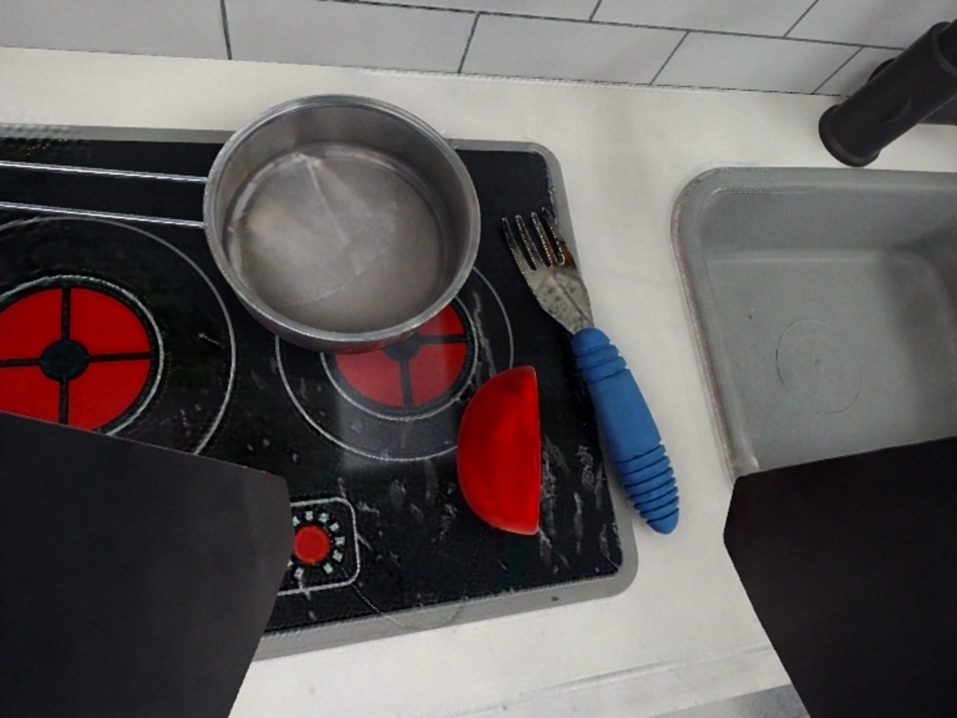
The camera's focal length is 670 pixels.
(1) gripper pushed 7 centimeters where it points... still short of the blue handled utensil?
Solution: Yes.
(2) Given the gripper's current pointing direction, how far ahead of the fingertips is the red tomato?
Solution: 9.8 centimeters in the pointing direction.
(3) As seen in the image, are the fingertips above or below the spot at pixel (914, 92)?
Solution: In the image, the fingertips are below the spot at pixel (914, 92).
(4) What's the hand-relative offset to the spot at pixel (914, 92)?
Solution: Should be 19.6 centimeters right, 2.7 centimeters up and 25.5 centimeters forward.
